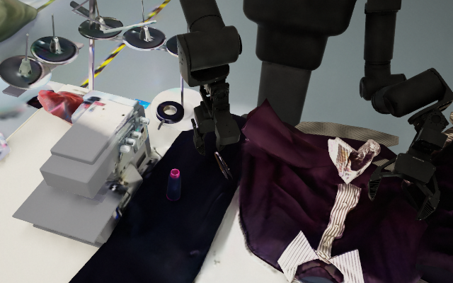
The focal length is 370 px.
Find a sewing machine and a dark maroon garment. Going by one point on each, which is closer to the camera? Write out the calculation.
Sewing machine: pixel (88, 191), depth ≈ 84.5 cm
Dark maroon garment: pixel (294, 151), depth ≈ 108.8 cm
Compare the depths: 84.5 < 108.8
Closer: sewing machine
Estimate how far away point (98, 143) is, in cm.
89.0
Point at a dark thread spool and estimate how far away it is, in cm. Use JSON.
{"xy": [173, 180], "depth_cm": 94.6}
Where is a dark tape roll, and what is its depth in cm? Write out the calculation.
Pixel: (169, 119)
Edges: (155, 112), (183, 112)
Apparent span = 183 - 155 = 28 px
Real span ≈ 8.5 cm
Distance = focal length × real span / apparent span = 370 × 8.5 / 28 = 112.3 cm
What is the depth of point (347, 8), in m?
1.047
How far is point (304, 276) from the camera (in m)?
0.889
